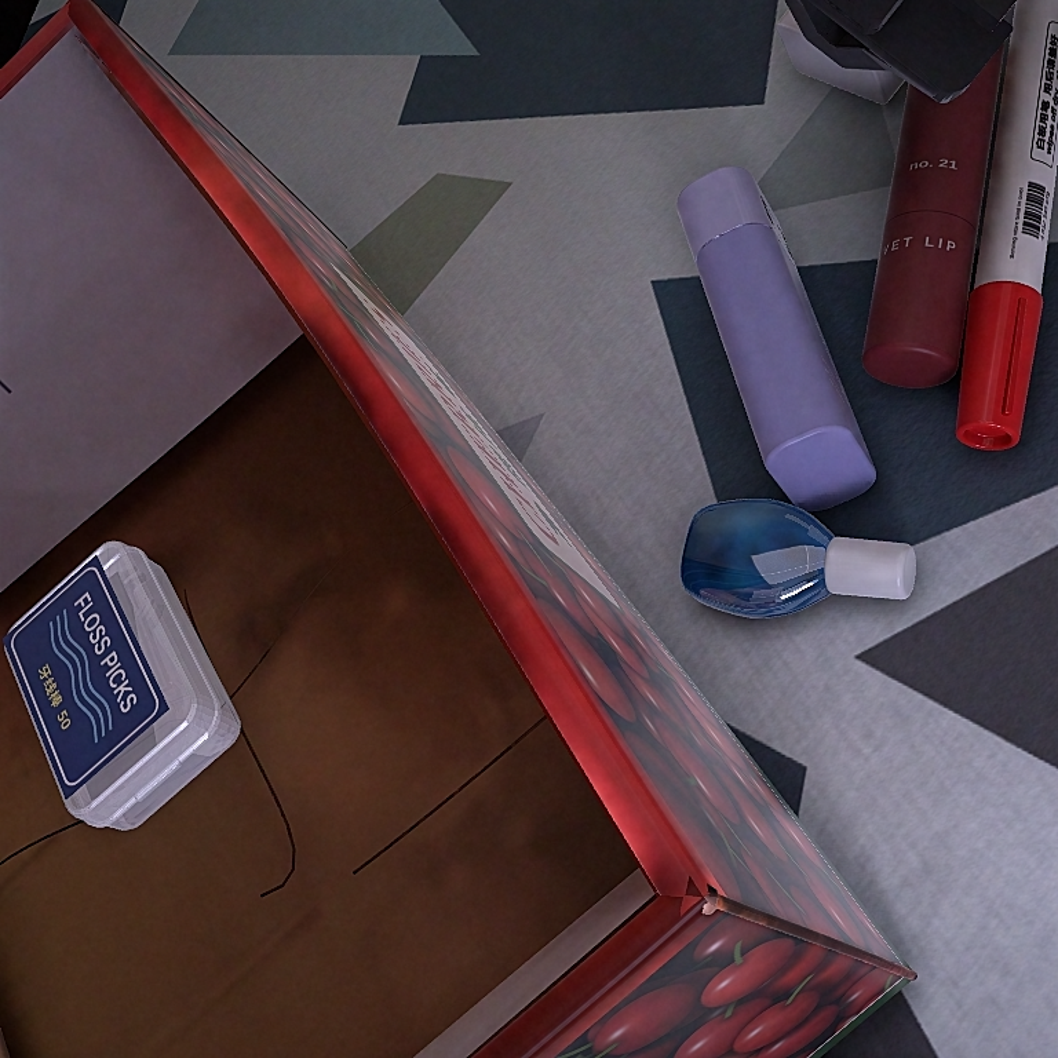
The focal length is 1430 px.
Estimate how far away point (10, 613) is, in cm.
46.6
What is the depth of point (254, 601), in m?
0.421
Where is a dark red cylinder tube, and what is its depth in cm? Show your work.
Pixel: (933, 250)
Opposite edges: (887, 204), (979, 219)
Size in pixels = √((979 - 887)² + (219 - 204)²) = 93 px
Real size ≈ 2.2 cm
Depth = focal length · real size / size in pixels = 1430 · 2.2 / 93 = 33.8 cm
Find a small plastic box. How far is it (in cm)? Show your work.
Pixel: (143, 656)
Opposite edges: (34, 728), (201, 644)
Size in pixels = √((201 - 34)² + (728 - 644)²) = 187 px
Real size ≈ 5.2 cm
Depth = focal length · real size / size in pixels = 1430 · 5.2 / 187 = 39.8 cm
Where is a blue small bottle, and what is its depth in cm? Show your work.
Pixel: (780, 547)
Opposite edges: (681, 554), (823, 561)
Size in pixels = √((823 - 681)² + (561 - 554)²) = 142 px
Real size ≈ 3.4 cm
Depth = focal length · real size / size in pixels = 1430 · 3.4 / 142 = 34.2 cm
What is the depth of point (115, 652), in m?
0.405
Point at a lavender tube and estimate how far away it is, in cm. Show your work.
Pixel: (795, 358)
Opposite edges: (706, 175), (834, 505)
Size in pixels = √((834 - 706)² + (505 - 175)²) = 354 px
Real size ≈ 8.9 cm
Depth = focal length · real size / size in pixels = 1430 · 8.9 / 354 = 36.0 cm
